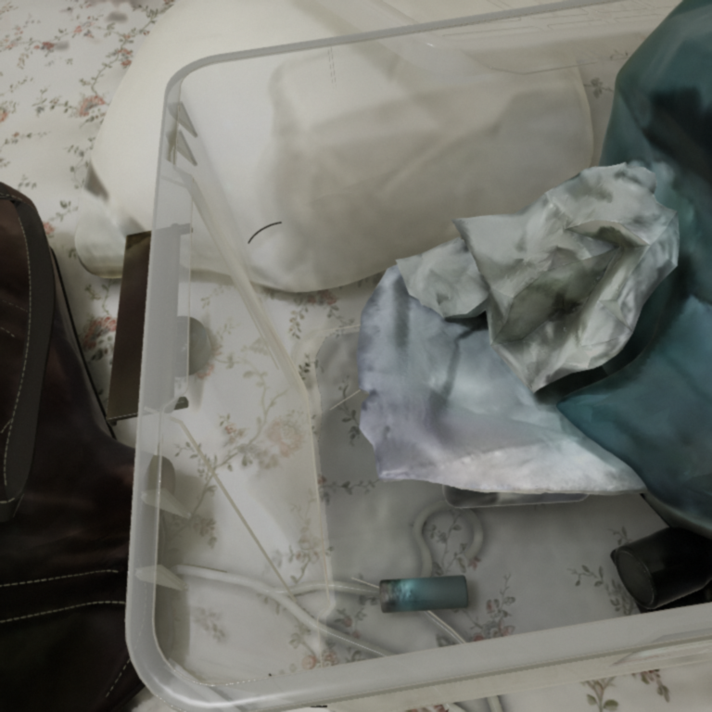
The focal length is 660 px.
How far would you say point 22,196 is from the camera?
0.611 metres

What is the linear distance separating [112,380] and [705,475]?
303 mm

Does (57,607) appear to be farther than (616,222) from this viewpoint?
Yes

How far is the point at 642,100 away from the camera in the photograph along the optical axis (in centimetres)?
38.0

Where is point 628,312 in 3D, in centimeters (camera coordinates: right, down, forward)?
(13.3, -2.1, 32.4)

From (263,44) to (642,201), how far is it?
392 mm

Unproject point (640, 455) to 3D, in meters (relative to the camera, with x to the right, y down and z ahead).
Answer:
(0.160, 0.056, 0.372)

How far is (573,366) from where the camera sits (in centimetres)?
35.9

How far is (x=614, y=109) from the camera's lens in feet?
1.485

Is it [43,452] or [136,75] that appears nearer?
[43,452]

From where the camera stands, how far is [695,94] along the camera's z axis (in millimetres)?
316

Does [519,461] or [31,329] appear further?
[31,329]

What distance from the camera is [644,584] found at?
1.404 ft

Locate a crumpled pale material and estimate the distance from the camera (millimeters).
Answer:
[515,287], 379 millimeters

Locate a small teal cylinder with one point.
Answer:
[407,589]

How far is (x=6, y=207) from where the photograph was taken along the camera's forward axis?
22.80 inches

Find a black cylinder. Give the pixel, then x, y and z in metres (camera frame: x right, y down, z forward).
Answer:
(654, 569), at (0.189, 0.135, 0.419)

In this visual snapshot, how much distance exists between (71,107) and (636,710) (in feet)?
2.768

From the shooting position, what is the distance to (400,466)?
372 millimetres

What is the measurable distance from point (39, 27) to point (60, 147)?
27.2cm
